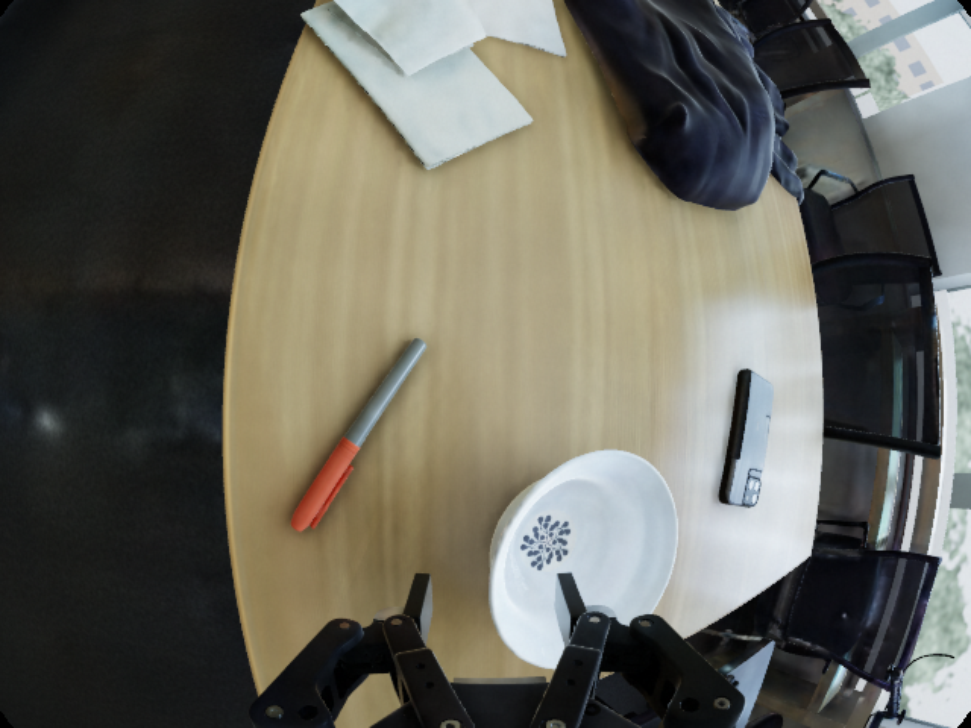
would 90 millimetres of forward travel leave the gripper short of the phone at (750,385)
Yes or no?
yes

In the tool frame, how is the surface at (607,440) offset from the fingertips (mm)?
92 to the right, 42 up, 137 forward

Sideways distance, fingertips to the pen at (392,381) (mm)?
59 to the left

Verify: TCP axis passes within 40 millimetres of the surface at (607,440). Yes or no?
no

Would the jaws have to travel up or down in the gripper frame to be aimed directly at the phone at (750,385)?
up

